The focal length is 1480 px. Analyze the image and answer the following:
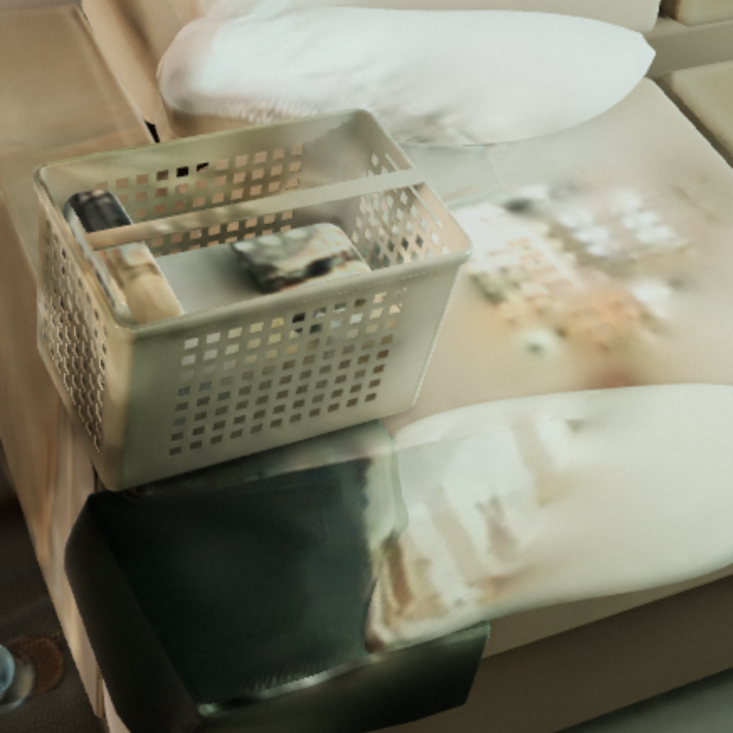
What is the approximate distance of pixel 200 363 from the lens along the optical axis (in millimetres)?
1614

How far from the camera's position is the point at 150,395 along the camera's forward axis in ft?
5.293

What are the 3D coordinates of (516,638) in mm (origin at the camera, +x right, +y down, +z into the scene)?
(185, 334, 1841)

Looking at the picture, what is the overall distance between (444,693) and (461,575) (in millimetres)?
151

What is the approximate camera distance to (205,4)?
215.3 cm

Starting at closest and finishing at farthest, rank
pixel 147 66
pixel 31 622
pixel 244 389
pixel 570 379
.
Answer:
pixel 244 389 < pixel 570 379 < pixel 147 66 < pixel 31 622

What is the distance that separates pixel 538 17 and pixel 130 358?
3.594 ft

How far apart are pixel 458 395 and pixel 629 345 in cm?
27.3

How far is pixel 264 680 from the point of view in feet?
5.267

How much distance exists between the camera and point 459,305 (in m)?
2.044

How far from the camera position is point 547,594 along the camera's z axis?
1.723 meters

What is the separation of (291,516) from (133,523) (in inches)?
7.30

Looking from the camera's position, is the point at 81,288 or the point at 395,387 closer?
the point at 81,288

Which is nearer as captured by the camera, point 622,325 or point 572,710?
point 622,325

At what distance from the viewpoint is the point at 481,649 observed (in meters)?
1.719

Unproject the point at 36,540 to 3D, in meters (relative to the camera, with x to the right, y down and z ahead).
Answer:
(-0.516, 0.272, 2.318)

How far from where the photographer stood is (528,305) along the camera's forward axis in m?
2.064
